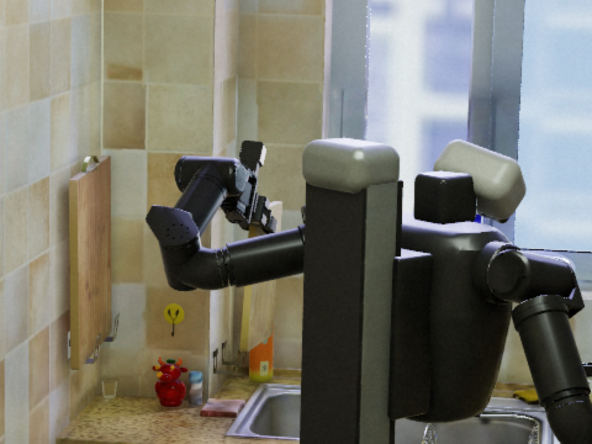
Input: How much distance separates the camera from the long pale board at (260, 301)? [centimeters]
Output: 384
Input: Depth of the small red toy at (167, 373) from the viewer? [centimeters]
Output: 390
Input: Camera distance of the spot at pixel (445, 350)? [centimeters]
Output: 303
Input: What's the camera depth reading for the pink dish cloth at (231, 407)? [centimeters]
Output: 388
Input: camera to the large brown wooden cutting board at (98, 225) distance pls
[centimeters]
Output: 379
